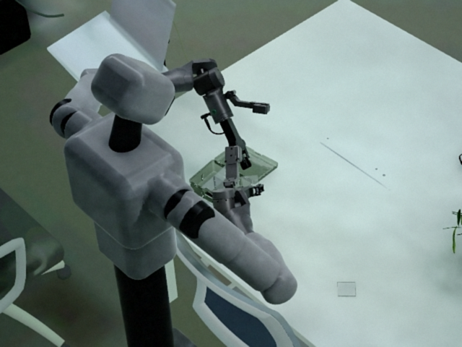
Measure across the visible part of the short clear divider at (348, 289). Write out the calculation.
Real size ≈ 4.9 cm
Edge pixels: (337, 289), (355, 289)
Size in the image = 355 - 337 = 18 px
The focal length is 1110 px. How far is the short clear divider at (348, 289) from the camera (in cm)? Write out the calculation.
Depth = focal length * real size / size in the image = 1110 * 4.9 / 18 = 302.2 cm
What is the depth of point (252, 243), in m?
2.555
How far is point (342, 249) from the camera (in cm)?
312.1
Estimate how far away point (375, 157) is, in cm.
338.1
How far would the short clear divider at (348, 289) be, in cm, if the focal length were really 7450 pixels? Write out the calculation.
Depth = focal length * real size / size in the image = 7450 * 4.9 / 18 = 2028.1 cm
